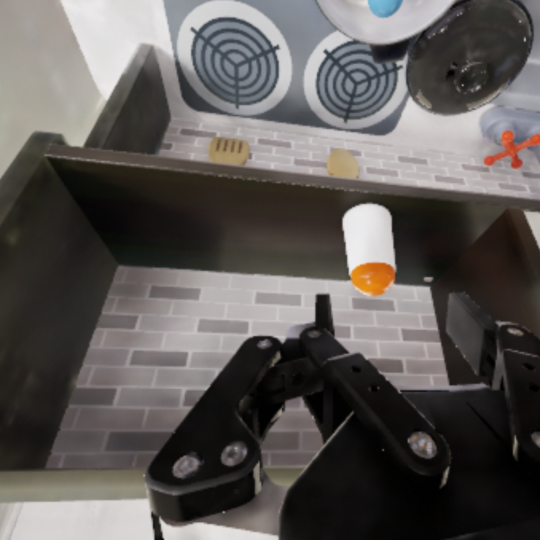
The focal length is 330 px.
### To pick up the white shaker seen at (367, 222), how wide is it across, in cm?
That'd be about 2.9 cm.

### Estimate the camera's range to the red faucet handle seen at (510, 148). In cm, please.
37.1 cm, roughly.

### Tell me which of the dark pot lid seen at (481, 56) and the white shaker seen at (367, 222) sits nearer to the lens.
The white shaker is closer to the camera.

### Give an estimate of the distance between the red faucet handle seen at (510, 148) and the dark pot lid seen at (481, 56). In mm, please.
~106 mm

